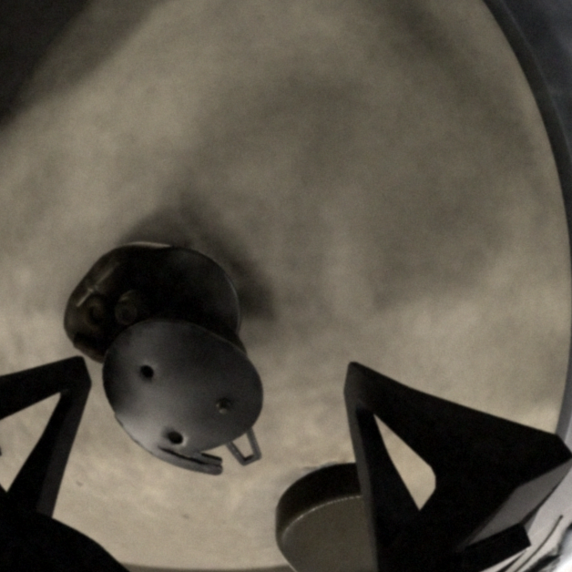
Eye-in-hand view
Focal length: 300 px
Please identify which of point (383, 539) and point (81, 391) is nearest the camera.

point (383, 539)

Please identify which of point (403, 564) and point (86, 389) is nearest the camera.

point (403, 564)

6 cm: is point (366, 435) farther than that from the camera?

yes

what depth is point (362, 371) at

8.9 cm

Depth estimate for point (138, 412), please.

8.6 cm

